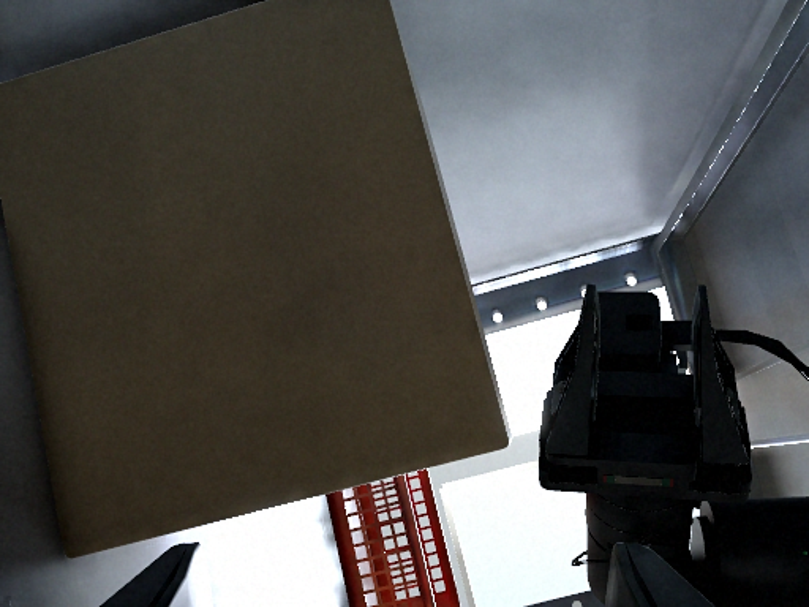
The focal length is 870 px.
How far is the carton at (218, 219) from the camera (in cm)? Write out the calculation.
Actual size ~ 19.1 cm
Endpoints: (170, 30), (290, 503)
Size in pixels = sqrt((290 - 170)**2 + (503 - 30)**2) = 488 px
Depth = focal length * actual size / size in pixels = 870 * 19.1 / 488 = 34.1 cm
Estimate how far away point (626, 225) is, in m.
0.906
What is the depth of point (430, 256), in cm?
32.1
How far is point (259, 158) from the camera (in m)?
0.335
